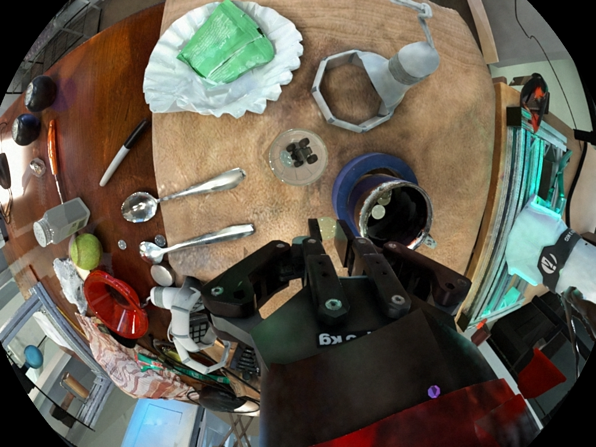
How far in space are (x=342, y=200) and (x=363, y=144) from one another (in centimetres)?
7.4

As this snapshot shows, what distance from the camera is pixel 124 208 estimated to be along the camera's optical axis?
248 millimetres

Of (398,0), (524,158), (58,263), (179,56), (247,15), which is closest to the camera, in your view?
(398,0)

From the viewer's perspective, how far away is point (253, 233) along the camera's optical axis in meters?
0.27

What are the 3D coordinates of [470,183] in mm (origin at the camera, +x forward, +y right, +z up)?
(255, 258, 59)

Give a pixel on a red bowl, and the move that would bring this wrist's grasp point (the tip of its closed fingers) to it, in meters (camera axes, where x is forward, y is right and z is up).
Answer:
[98, 287], offset (0.107, -0.396, -0.115)

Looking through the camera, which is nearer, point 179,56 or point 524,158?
point 179,56

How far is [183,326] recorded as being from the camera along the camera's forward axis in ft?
0.76

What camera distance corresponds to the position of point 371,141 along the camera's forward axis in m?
0.24

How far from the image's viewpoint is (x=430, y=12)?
7.1 centimetres

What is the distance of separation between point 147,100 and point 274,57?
0.456 feet

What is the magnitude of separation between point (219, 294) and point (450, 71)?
0.35 m

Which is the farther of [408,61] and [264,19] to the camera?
[264,19]

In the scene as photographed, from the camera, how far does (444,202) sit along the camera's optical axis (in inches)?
10.57

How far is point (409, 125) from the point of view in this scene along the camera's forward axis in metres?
0.22

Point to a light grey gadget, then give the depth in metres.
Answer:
(409, 67), 0.112 metres

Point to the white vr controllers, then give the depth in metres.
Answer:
(180,301), 0.247 metres

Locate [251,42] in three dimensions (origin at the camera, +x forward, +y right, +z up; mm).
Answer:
(168, -48, 185)

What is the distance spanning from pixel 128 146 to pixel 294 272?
27.5cm

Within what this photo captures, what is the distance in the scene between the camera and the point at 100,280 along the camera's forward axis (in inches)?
10.01
